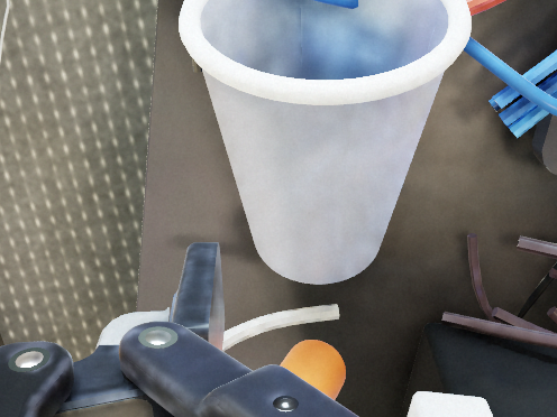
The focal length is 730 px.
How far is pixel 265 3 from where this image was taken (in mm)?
254

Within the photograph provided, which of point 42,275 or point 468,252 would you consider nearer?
point 468,252

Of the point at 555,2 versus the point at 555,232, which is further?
the point at 555,232

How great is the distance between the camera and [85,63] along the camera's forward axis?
99.9cm

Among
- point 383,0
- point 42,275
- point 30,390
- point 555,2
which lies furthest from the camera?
point 42,275

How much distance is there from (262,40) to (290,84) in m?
0.075

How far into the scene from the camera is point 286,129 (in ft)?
0.680

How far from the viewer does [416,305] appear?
330mm

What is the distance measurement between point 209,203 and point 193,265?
17.1 centimetres

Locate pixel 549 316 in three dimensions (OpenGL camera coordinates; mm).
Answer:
(120, -48, -325)

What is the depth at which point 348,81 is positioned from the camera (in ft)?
0.627

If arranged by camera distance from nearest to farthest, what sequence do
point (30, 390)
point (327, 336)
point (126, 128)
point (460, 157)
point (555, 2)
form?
point (30, 390) → point (555, 2) → point (460, 157) → point (327, 336) → point (126, 128)

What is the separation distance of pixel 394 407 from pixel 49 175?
0.824m

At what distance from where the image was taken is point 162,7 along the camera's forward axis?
0.282 meters

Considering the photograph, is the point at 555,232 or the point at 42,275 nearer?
the point at 555,232

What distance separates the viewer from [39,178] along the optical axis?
1.065 metres

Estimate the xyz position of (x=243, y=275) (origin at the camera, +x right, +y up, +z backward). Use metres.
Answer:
(-0.016, -0.030, -0.325)

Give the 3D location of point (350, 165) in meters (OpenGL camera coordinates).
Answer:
(0.022, 0.013, -0.219)

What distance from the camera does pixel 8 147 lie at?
1.047 m

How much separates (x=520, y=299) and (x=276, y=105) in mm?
181

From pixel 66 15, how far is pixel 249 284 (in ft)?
2.500

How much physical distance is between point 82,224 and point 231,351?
0.801 meters

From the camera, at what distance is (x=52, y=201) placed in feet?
3.537
